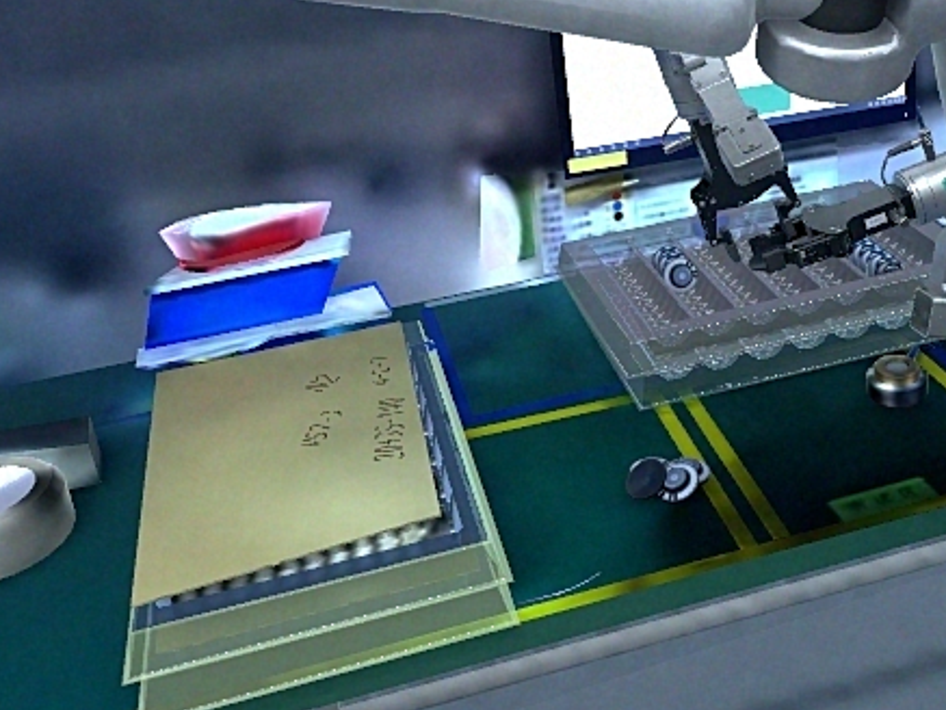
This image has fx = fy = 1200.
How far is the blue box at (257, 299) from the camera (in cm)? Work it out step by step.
Physical size: about 19.4 cm
Edges: (147, 322), (331, 284)
Size in pixels = sqrt((331 - 147)^2 + (322 - 284)^2) = 188 px
Depth = focal length * physical size / size in pixels = 1200 * 19.4 / 188 = 123.8 cm
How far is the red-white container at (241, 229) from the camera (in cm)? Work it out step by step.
Physical size: about 17.4 cm
Edges: (169, 245), (328, 211)
Size in pixels = sqrt((328 - 169)^2 + (245 - 211)^2) = 163 px
Depth = focal length * physical size / size in pixels = 1200 * 17.4 / 163 = 128.1 cm
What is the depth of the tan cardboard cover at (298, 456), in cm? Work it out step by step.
Physical size: about 23.4 cm
Edges: (143, 490), (423, 430)
Size in pixels = sqrt((423 - 143)^2 + (490 - 430)^2) = 286 px
Depth = focal length * physical size / size in pixels = 1200 * 23.4 / 286 = 98.2 cm
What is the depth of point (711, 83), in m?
0.990
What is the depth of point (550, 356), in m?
1.312
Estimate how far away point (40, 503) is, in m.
1.057
